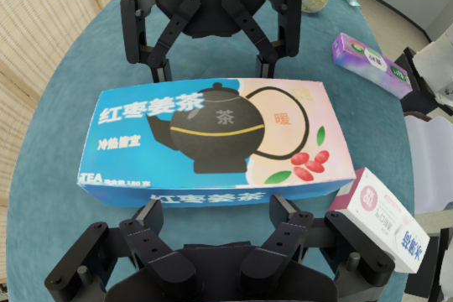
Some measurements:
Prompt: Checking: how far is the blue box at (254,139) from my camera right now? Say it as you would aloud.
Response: five inches

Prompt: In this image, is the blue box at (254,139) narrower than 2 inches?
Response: no

